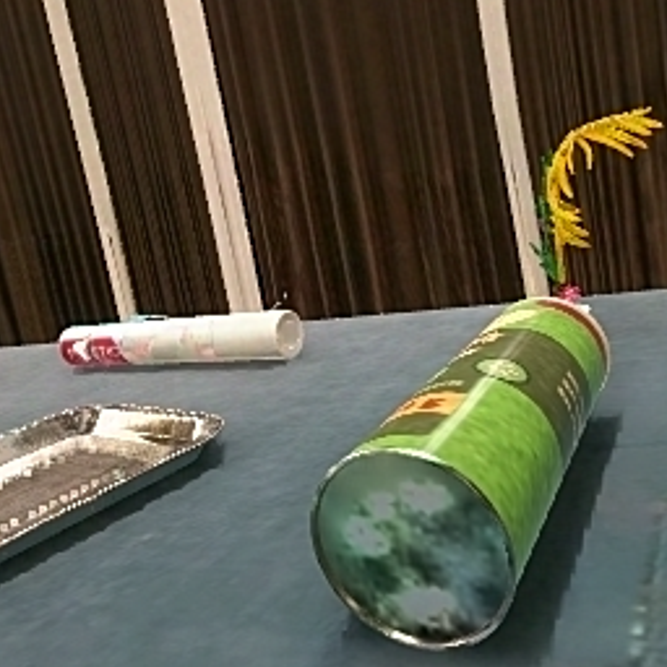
<question>Distance from camera: which is greater, the plastic bag roll at (191, 334) or the rectangular metal tray at (141, 449)? Reply in plain English.</question>
<answer>Depth comparison of the plastic bag roll at (191, 334) and the rectangular metal tray at (141, 449): the farther is the plastic bag roll.</answer>
<question>Less than 20 inches between the lens and pixel (564, 384)?</question>
<answer>yes</answer>
<question>What distance is pixel (63, 517) from the camera at? Reply in plain English.</question>
<answer>Looking through the camera, pixel (63, 517) is about 13.9 inches away.</answer>
<question>dist the plastic bag roll at (191, 334) to the yellow feather ornament at (553, 170)? Reply in plain English.</question>
<answer>Measured point to point, the plastic bag roll at (191, 334) and the yellow feather ornament at (553, 170) are 14.3 inches apart.</answer>
<question>How much more remote from the camera is pixel (157, 272) than the yellow feather ornament at (553, 170)? Reply in plain English.</question>
<answer>Relative to the yellow feather ornament at (553, 170), pixel (157, 272) is further back by 31.9 inches.</answer>
<question>From the camera's point of view, is pixel (525, 306) or pixel (316, 165) farther away? Reply in plain English.</question>
<answer>Of pixel (316, 165) and pixel (525, 306), the more distant from the viewpoint is pixel (316, 165).</answer>
<question>How far does the camera sit from pixel (376, 220)? Reply in plain English.</question>
<answer>Measured from the camera, pixel (376, 220) is 42.4 inches away.</answer>
<question>Please tell me the depth of pixel (3, 76) as seen from the camera. Reply in plain English.</question>
<answer>The image puts pixel (3, 76) at a depth of 54.3 inches.</answer>
